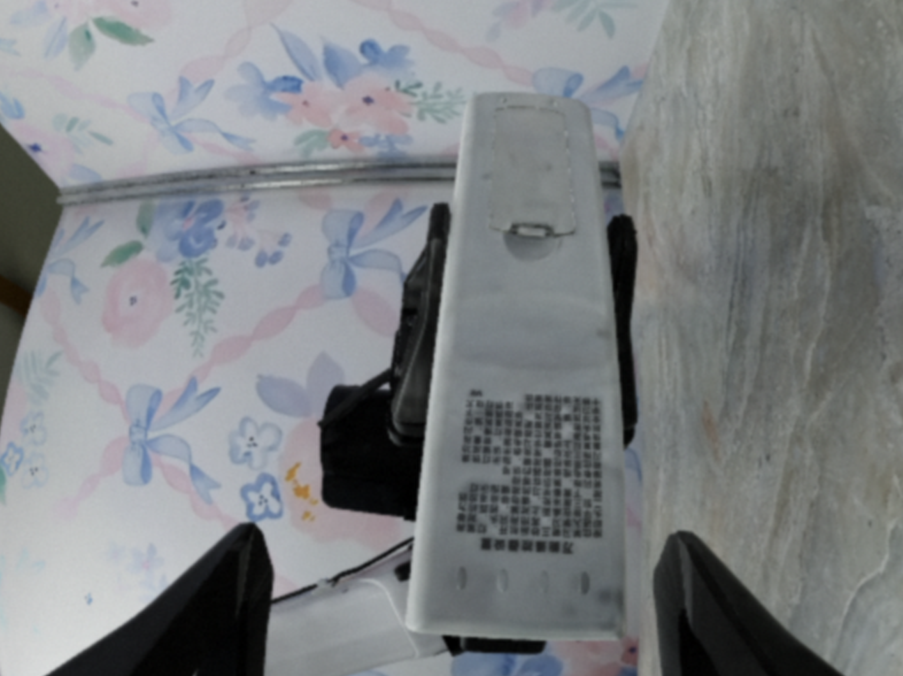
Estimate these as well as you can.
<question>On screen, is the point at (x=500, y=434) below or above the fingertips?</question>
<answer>Above</answer>
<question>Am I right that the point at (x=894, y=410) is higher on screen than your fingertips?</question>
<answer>Yes</answer>
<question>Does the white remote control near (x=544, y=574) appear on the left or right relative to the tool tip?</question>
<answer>Right</answer>
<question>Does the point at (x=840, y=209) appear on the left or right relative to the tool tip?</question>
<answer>Right</answer>
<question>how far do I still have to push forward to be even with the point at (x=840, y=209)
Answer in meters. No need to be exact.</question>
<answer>0.18 meters</answer>
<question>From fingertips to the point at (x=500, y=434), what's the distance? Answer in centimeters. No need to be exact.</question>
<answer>4 centimeters</answer>
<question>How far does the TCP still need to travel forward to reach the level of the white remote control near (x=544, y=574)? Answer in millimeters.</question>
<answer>8 millimeters</answer>
